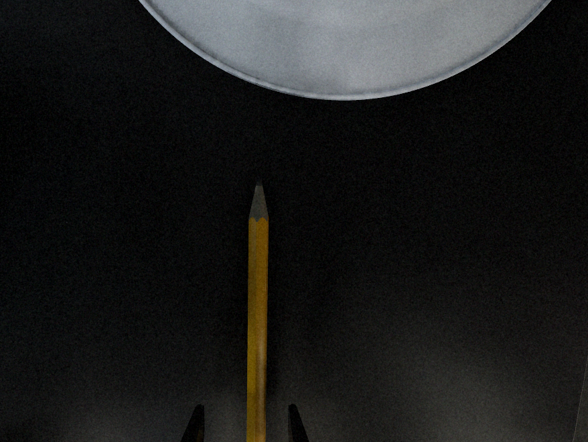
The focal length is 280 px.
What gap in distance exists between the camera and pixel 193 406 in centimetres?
12.3

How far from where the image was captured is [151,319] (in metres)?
0.112

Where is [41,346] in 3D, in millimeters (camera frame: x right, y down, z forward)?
(-104, 50, 107)

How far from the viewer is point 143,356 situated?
11.5cm

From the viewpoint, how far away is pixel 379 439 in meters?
0.139

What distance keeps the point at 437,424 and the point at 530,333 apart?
0.054m

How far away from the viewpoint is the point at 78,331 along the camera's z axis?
0.108m

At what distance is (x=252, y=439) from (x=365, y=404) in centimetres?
4.9

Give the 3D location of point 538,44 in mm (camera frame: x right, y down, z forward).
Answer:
(90, -68, 111)

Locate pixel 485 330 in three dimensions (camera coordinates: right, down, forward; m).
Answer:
(0.075, 0.042, 0.135)

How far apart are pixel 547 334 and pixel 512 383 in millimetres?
25

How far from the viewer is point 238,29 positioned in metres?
0.087

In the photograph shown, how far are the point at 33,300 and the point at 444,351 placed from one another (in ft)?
0.552

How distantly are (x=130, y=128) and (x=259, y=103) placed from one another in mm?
50

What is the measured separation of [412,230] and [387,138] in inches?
1.49

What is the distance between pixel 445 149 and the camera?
0.114 metres

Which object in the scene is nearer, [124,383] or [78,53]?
[78,53]

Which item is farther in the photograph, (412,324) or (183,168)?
(412,324)

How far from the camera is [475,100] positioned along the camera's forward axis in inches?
4.40

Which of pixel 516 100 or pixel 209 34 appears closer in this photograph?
pixel 209 34

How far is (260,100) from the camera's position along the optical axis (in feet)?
0.324
